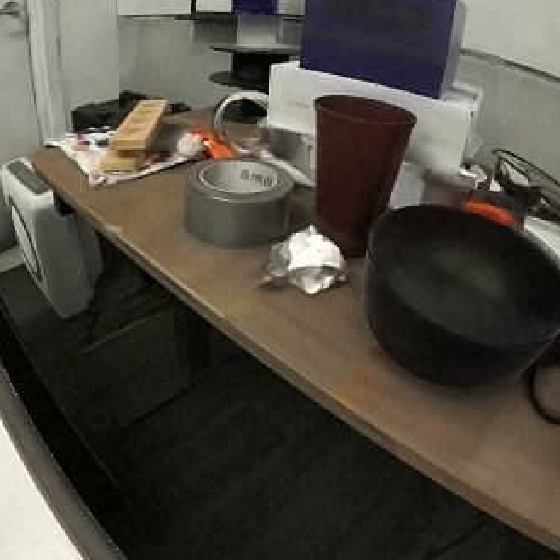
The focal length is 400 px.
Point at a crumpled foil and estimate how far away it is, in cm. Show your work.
Location: (302, 266)
Endpoints: (279, 276), (338, 246)
Apparent size = sqrt((338 - 279)^2 + (276 - 246)^2) = 66 px
True size: about 5.5 cm
Distance = focal length * true size / apparent size = 400 * 5.5 / 66 = 33.3 cm
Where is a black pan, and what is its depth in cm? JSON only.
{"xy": [482, 312], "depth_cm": 28.3}
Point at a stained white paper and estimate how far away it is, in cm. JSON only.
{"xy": [162, 155], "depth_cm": 54.8}
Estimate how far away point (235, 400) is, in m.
1.020
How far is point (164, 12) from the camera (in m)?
1.145
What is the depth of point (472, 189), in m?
0.369
